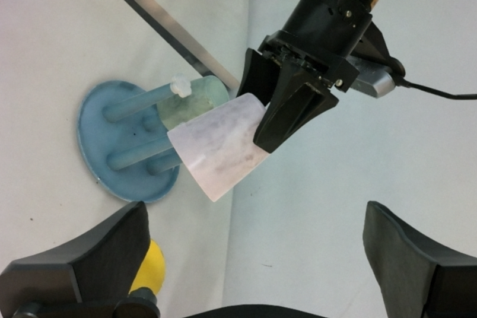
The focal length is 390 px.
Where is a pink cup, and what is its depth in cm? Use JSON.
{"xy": [197, 140], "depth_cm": 31.8}
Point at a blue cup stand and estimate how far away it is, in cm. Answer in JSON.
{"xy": [121, 166], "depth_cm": 51.5}
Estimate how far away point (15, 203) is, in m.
0.410
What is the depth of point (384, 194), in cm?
58.0
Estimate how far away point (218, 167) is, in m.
0.320
